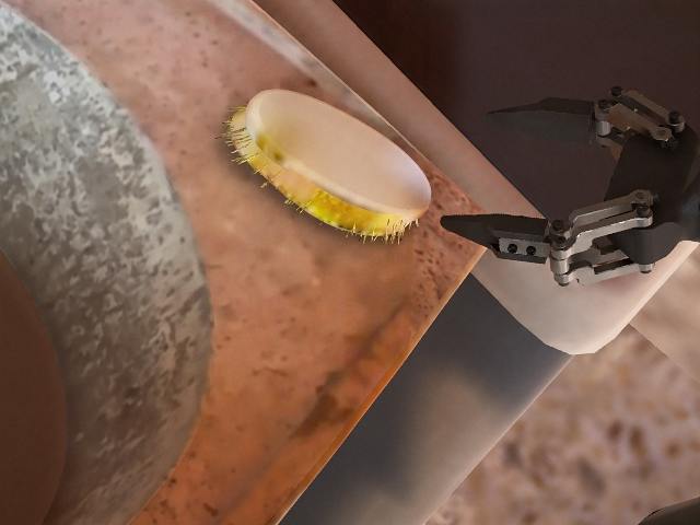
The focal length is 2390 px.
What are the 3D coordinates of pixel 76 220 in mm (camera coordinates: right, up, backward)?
(-153, 24, -1336)

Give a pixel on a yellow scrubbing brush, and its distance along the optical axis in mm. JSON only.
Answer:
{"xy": [335, 172], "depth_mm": 1312}

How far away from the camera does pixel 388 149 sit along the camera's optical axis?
1.337 metres

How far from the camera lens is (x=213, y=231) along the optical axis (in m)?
1.293

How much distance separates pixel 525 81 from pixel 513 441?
1.115m

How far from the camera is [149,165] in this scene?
1306 millimetres

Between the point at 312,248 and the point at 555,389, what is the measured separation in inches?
53.39

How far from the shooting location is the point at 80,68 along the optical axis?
1.321m

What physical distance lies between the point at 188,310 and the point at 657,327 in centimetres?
155.7

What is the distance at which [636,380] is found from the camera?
269.9 centimetres

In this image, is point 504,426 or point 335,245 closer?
point 335,245

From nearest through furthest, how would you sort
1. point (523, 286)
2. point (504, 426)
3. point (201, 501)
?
point (201, 501), point (523, 286), point (504, 426)

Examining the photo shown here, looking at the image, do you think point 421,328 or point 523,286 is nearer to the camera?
point 421,328

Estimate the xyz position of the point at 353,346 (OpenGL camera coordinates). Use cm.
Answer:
(0.2, -4.5, -128.7)

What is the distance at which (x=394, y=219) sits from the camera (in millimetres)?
1325

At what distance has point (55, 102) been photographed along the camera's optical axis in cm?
133.2

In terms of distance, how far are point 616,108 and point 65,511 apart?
1.203 feet

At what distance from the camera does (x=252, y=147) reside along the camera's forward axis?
1313 millimetres
